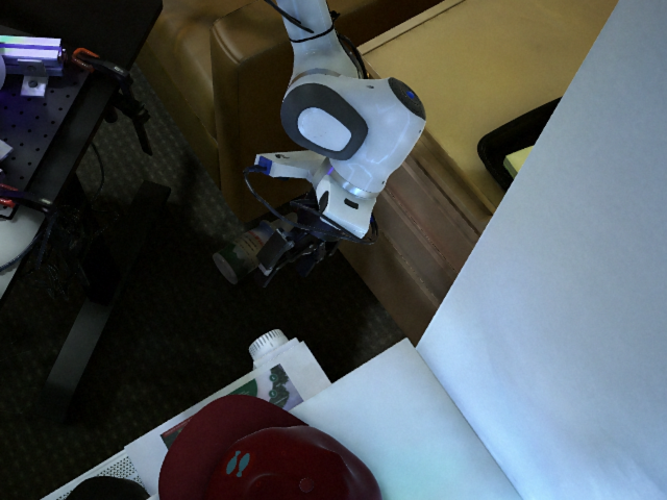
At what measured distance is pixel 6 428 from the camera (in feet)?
5.55

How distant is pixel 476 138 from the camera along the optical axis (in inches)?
48.29

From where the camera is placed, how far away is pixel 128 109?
4.088ft

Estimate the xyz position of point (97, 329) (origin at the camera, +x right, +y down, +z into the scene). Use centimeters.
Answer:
(-52.8, 17.8, 171.5)

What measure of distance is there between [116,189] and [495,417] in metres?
1.34

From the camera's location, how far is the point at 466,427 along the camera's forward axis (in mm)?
983

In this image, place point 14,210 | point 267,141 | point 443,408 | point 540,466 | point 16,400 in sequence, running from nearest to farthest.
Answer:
point 540,466 → point 443,408 → point 14,210 → point 267,141 → point 16,400

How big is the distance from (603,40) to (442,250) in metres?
0.91

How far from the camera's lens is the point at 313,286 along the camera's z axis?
1.89m

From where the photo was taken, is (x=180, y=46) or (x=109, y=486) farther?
(x=180, y=46)

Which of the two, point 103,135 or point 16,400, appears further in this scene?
point 103,135

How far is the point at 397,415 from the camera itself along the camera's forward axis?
0.98m

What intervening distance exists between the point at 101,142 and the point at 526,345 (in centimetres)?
154.4

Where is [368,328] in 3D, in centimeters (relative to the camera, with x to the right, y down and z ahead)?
(8.4, 19.0, 185.7)

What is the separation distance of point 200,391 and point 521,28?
1041 millimetres

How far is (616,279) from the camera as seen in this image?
0.57m

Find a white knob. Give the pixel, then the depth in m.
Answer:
(272, 343), 1.195 m

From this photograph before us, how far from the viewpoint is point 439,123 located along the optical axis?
1233 mm
